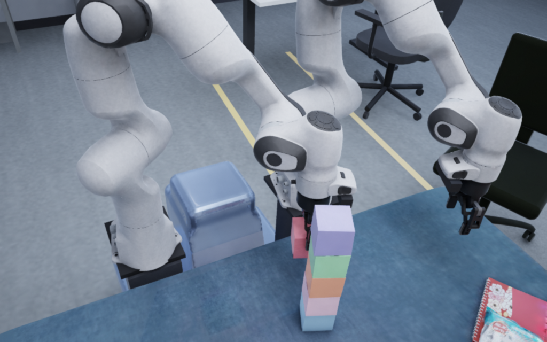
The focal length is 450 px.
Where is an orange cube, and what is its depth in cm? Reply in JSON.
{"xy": [333, 283], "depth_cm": 93.9}
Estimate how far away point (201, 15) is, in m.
0.769
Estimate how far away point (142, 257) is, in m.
1.143
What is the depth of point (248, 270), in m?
1.187
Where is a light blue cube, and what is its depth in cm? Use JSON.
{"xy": [313, 323], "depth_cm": 103.7}
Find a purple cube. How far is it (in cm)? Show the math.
Location: (327, 228)
Edge pixels: (332, 205), (332, 255)
Apparent span = 255 - 205 = 50 px
True span ≈ 9.7 cm
Depth = focal length * true span / apparent span = 450 * 9.7 / 50 = 87.3 cm
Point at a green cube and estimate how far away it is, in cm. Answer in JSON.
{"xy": [331, 264], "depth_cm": 89.9}
